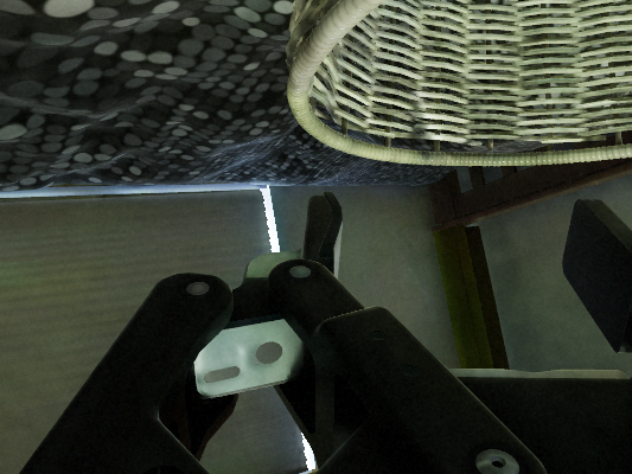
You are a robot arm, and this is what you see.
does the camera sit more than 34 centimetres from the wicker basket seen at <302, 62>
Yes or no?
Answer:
no
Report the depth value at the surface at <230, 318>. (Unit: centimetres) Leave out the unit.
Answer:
11.6
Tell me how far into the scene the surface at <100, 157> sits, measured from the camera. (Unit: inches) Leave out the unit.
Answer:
41.7
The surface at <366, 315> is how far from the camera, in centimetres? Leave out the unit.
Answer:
10.0
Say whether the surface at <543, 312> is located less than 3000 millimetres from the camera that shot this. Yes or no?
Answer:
yes
